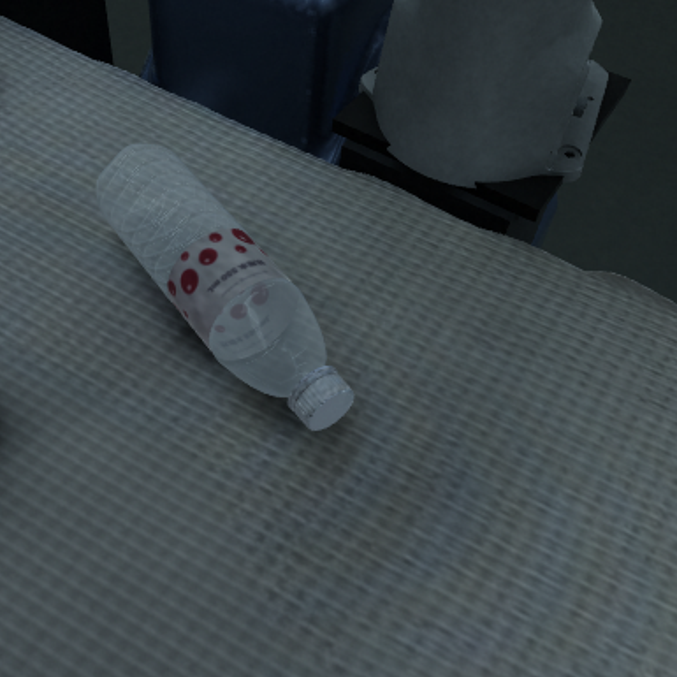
depth margin the spot at (x=357, y=327) over the spot at (x=451, y=630): 121 millimetres.
the clear plastic water bottle at (x=178, y=218) depth (from camera): 459 millimetres.
nearer item, the spot at (x=326, y=213) vs the spot at (x=194, y=440): The spot at (x=194, y=440).
distance from the spot at (x=357, y=327) to the clear plastic water bottle at (x=178, y=218): 127 millimetres.
the spot at (x=27, y=623) camera depth: 359 millimetres.
